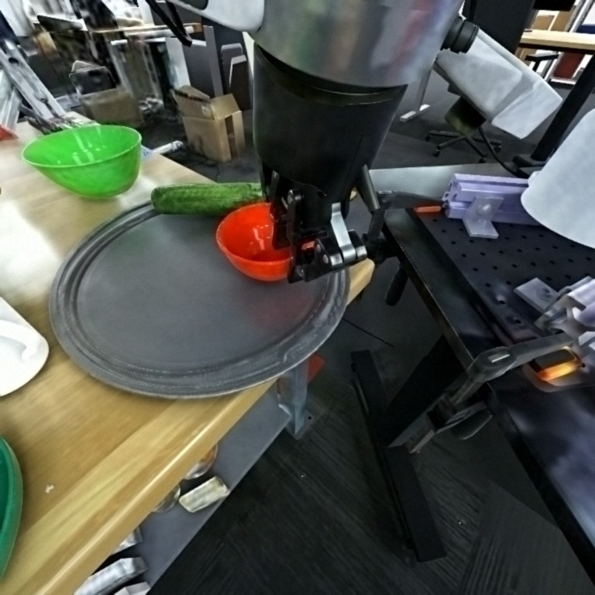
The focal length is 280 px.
Input: Work out how far the green bowl at (x=109, y=155) is from the camera's viewpoint. Give it in m.
Output: 0.491 m
Input: Work out how far the spot at pixel (x=93, y=503) is from the camera's viewpoint. Give it in m.
Output: 0.190 m
Input: Work out how far the spot at pixel (x=192, y=375) is from the camera's viewpoint. Give it in m.
Output: 0.244 m
Input: Work out how far the spot at pixel (x=448, y=552) is from the camera's viewpoint. Give it in m.
Output: 0.738 m
